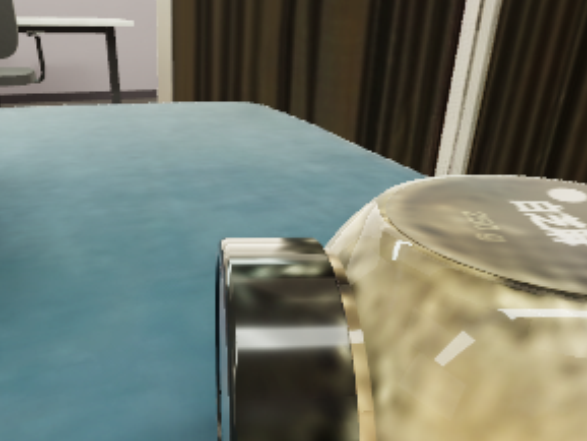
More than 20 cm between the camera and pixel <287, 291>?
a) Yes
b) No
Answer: b
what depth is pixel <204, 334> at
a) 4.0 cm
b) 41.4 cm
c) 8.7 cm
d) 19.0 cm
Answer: d
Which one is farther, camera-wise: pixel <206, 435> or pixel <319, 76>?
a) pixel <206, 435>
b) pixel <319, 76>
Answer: b
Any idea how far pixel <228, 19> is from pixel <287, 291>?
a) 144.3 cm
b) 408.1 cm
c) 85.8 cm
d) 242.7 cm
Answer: c
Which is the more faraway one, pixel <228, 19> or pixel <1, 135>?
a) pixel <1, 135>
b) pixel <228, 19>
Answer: b
